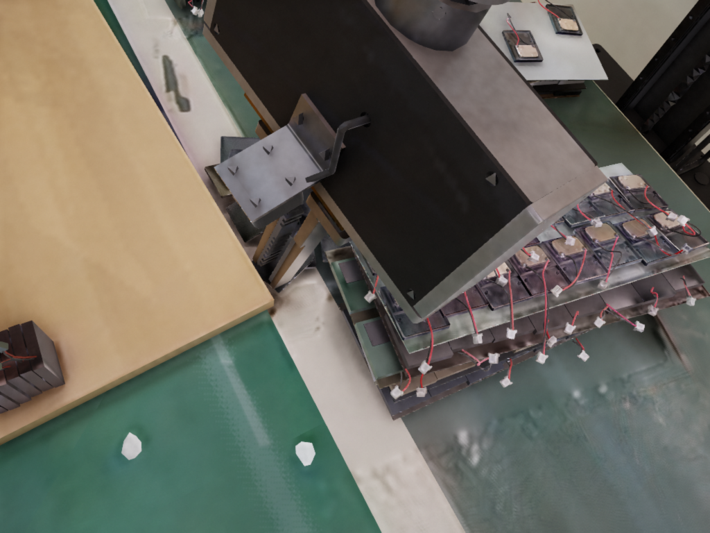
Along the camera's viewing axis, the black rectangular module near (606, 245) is 31.2 cm out.
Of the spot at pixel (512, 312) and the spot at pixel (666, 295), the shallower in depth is the spot at pixel (512, 312).
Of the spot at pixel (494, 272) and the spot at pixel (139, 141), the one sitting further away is the spot at pixel (139, 141).
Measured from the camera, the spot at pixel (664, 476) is 32.3 cm away.
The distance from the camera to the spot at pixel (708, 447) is 33.6 cm.
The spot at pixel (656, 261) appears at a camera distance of 31.0 cm.
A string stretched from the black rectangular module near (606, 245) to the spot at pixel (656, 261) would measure 2.8 cm.
